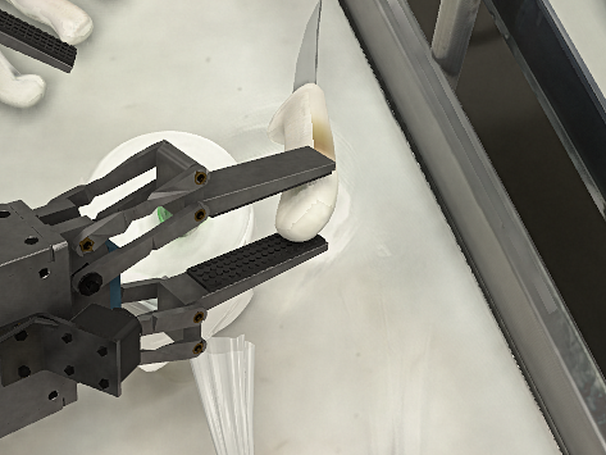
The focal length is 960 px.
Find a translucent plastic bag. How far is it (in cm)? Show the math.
Location: (218, 388)
Opposite edges: (201, 400), (253, 400)
Size in pixels = 253 − 201 = 52 px
Physical size ≈ 3.1 cm
Distance = focal length × physical size / size in pixels = 960 × 3.1 / 52 = 57.2 cm
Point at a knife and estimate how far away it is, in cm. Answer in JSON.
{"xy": [285, 128], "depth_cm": 54.8}
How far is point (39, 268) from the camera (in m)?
0.36
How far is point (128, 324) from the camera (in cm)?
37.0
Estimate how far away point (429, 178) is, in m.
0.85
